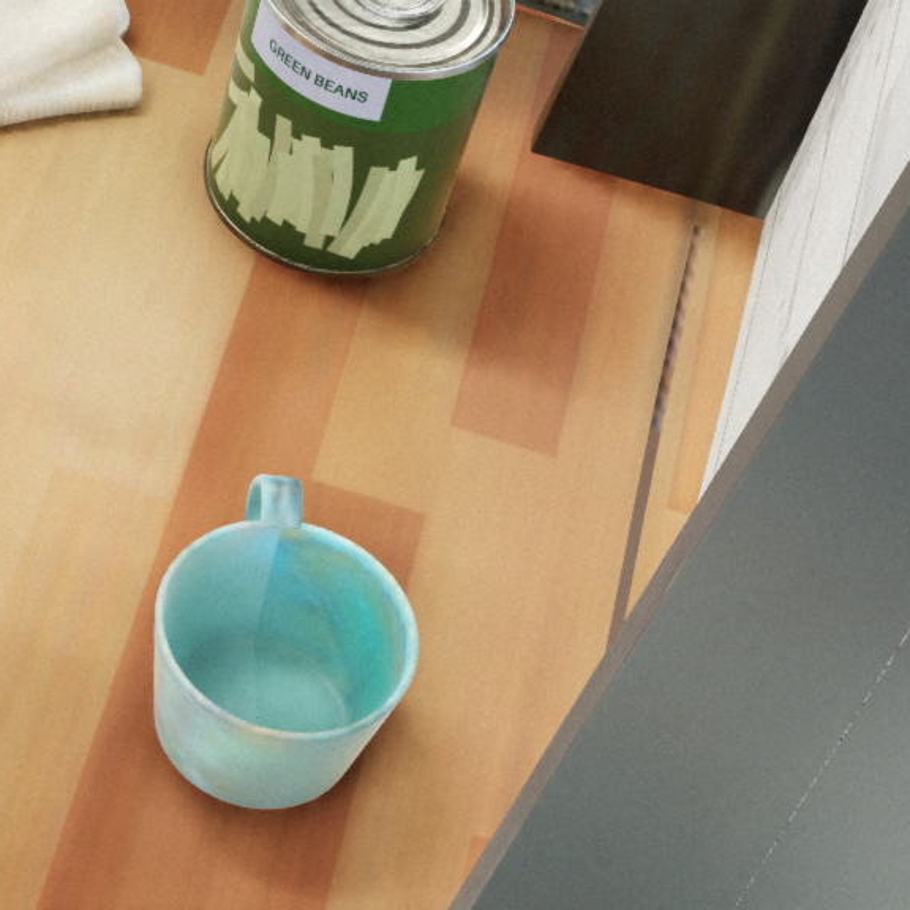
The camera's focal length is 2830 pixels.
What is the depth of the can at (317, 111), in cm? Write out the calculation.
Actual size ≈ 6.3 cm
Endpoints: (225, 86), (464, 151)
Apparent size = √((464 − 225)² + (151 − 86)²) = 248 px
Depth = focal length × actual size ÷ apparent size = 2830 × 6.3 ÷ 248 = 71.9 cm
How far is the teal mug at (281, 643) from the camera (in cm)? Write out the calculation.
Actual size ≈ 6.4 cm
Endpoints: (169, 759), (369, 554)
Apparent size = √((369 − 169)² + (759 − 554)²) = 286 px
Depth = focal length × actual size ÷ apparent size = 2830 × 6.4 ÷ 286 = 63.3 cm
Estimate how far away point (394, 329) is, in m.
0.73
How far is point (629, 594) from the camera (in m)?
0.70
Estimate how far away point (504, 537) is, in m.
0.70
